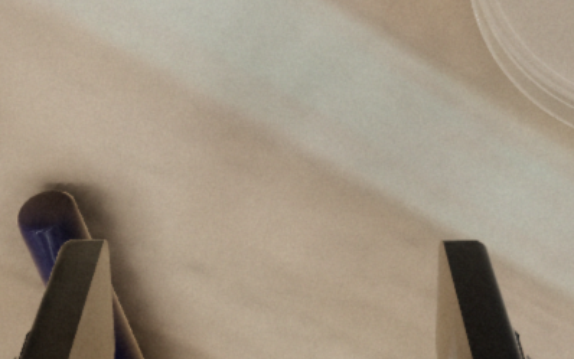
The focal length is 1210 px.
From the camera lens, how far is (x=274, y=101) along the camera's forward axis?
196 mm

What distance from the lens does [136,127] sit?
0.655 feet

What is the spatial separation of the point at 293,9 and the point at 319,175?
34 millimetres

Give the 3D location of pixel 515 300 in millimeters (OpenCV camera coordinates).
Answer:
(43, 23, 227)

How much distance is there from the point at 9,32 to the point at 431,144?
7.1cm

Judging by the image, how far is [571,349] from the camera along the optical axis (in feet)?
0.774

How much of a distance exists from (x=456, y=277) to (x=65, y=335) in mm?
52

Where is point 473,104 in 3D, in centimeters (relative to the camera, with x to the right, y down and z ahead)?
(3.0, -1.2, 19.7)

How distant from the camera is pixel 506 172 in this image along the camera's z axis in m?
0.206

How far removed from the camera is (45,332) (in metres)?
0.152

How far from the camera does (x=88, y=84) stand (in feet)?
0.636

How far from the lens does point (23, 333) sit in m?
0.233

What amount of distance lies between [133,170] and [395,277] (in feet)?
0.174

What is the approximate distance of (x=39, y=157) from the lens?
20.4 cm

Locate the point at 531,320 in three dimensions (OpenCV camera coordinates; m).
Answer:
(0.046, 0.027, 0.231)

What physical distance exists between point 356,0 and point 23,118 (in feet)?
0.193

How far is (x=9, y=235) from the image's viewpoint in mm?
216
